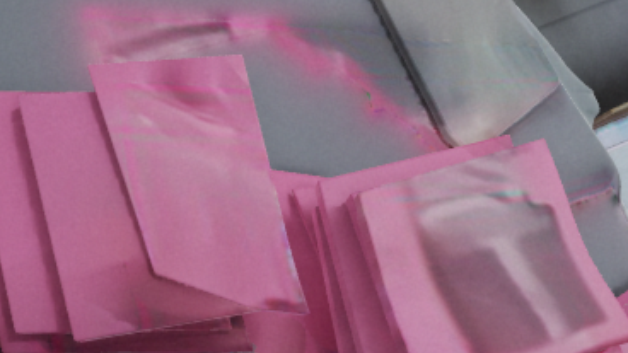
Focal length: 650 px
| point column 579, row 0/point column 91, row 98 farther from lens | Point column 579, row 0 |
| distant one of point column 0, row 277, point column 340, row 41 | Point column 340, row 41 |
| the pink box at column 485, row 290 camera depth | 474 millimeters |
